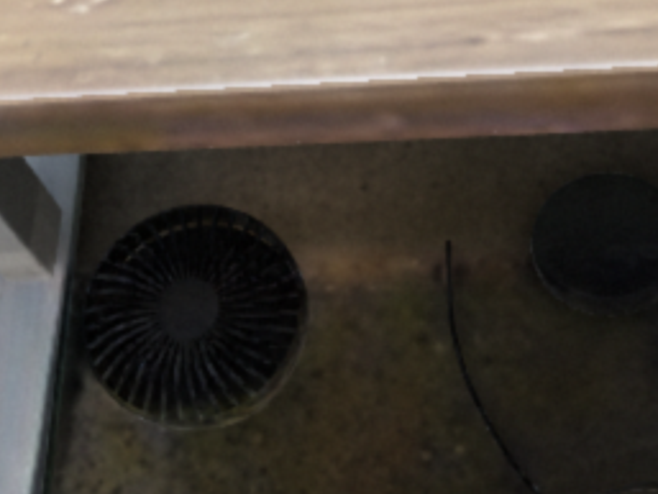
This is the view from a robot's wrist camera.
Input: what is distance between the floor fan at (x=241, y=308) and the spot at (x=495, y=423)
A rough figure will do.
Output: 25 cm.
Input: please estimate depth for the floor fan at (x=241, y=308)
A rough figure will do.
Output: 116 cm.
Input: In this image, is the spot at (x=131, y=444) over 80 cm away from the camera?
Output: Yes.
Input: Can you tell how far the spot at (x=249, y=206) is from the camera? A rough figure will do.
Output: 127 cm.
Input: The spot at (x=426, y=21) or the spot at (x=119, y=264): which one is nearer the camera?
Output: The spot at (x=426, y=21).
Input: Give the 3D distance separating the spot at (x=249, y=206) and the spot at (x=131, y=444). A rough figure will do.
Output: 26 cm.
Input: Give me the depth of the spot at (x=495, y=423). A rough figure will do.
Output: 114 cm.
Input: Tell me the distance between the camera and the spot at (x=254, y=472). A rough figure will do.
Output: 115 cm.
